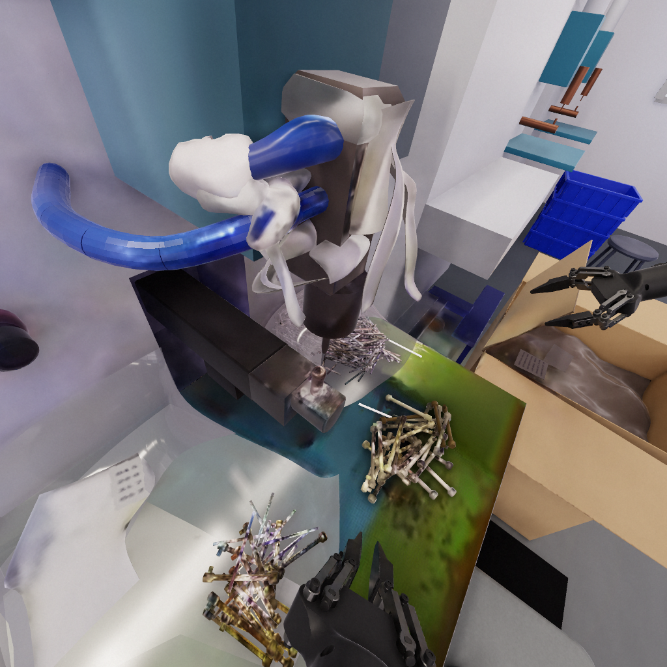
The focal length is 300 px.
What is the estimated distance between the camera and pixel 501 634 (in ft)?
2.499

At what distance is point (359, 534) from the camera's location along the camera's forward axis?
290 millimetres

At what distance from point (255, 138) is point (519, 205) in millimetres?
1202

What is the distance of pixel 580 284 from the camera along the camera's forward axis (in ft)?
1.749

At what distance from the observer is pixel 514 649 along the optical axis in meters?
0.746

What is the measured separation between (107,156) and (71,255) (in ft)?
0.306

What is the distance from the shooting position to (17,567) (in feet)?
0.817

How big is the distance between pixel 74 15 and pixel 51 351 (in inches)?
10.68

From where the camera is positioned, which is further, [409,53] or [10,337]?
[409,53]

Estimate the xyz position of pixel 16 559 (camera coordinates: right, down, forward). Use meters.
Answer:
(-0.261, 0.187, 0.249)

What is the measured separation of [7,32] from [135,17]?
106mm

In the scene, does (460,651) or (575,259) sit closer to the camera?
(460,651)

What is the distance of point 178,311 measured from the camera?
43.7 centimetres

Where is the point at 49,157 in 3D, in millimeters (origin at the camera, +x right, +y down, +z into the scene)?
(-215, -133, 229)

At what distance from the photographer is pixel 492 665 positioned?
0.722 metres

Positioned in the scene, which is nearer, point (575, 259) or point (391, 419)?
point (391, 419)

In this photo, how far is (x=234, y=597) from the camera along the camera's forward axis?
0.315 metres
